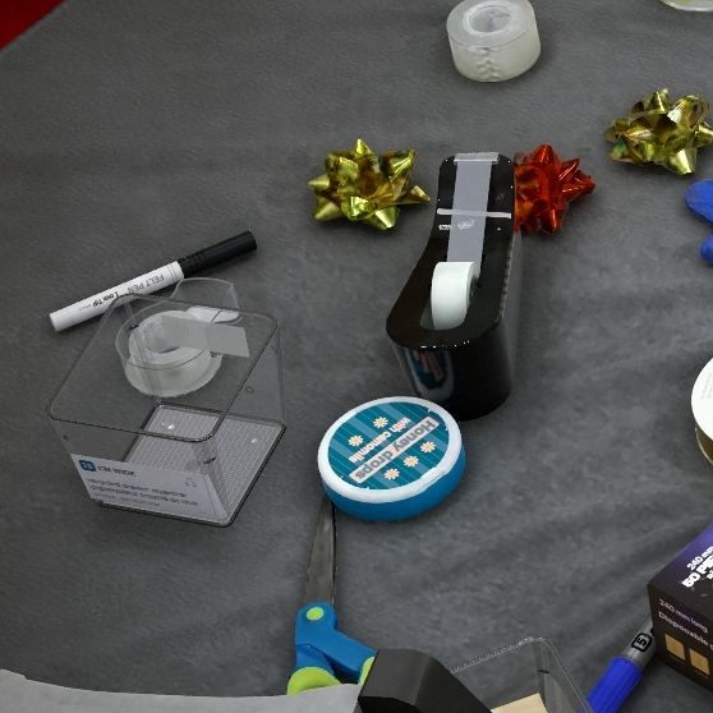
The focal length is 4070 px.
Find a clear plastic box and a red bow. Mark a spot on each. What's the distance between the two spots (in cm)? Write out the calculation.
Clear plastic box: pixel (145, 437), depth ≈ 215.3 cm
Red bow: pixel (544, 184), depth ≈ 235.3 cm
Offset in the image plane ≈ 25.0 cm
Depth offset = 235.3 - 215.3 = 20.0 cm
Total distance = √(offset in the image plane² + depth offset²) = √(25.0² + 20.0²) = 32.0 cm
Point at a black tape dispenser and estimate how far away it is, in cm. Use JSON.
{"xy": [454, 364], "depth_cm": 219.6}
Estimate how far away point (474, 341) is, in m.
2.188
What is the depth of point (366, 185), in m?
2.381
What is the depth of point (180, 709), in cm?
161.9
